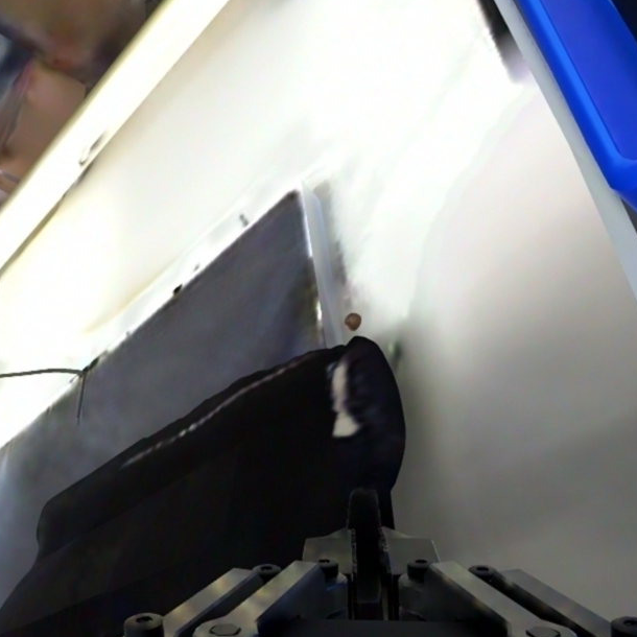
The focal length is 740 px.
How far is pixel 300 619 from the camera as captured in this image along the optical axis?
0.470ft

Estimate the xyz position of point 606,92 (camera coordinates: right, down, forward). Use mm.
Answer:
(136, -107, 355)

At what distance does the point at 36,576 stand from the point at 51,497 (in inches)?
3.01

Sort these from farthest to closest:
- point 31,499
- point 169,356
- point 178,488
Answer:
point 31,499
point 169,356
point 178,488

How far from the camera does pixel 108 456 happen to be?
0.413 metres

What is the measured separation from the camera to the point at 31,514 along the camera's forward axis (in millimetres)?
458

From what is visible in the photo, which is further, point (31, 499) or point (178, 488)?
point (31, 499)

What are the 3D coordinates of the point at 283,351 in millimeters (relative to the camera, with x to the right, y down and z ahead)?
(-16, 15, 330)

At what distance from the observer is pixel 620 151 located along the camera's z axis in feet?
0.976

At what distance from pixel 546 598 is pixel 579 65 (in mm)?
271

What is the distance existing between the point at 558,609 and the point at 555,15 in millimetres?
317

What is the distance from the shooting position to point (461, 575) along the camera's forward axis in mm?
148

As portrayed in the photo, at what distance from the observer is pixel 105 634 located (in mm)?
301

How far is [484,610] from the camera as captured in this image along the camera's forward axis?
134 millimetres

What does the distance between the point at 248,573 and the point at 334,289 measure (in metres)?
0.204

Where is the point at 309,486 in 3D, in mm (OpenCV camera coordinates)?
(-3, 57, 255)

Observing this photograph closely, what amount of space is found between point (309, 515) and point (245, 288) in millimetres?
151

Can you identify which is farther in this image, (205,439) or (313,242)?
(313,242)

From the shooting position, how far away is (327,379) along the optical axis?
0.945 ft

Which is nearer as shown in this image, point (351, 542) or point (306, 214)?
point (351, 542)

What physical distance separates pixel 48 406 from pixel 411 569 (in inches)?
15.58

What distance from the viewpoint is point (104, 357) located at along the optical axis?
1.523ft

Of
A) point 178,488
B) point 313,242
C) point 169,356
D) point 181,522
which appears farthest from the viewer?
point 169,356
